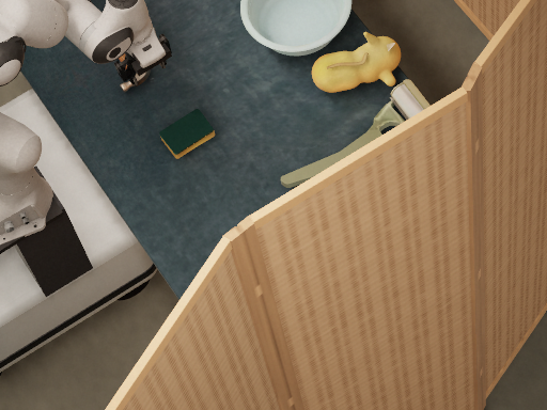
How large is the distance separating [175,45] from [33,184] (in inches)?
21.31

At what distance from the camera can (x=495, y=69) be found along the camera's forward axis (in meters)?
3.35

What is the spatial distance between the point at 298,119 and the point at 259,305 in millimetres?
1059

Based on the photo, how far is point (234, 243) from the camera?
316.7 cm

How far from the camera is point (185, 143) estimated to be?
14.370 feet

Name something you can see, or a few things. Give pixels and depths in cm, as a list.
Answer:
- yellow plush toy (384,52): 435.9 cm

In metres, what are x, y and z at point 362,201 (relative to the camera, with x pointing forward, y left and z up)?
(3.352, -0.163, 0.007)

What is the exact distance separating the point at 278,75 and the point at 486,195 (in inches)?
34.71

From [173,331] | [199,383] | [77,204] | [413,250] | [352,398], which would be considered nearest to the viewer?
[173,331]

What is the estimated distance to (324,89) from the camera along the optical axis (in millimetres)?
4383

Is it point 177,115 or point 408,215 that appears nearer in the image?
point 408,215

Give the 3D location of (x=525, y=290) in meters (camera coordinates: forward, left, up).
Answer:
(4.542, -0.621, -0.212)

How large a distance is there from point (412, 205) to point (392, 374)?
0.77 m

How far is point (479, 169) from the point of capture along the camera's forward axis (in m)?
3.56

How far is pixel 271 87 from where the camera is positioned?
175.45 inches

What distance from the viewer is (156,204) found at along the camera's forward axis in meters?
4.35

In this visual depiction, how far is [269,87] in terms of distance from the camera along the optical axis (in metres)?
4.46

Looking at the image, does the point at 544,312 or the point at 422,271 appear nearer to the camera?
the point at 422,271
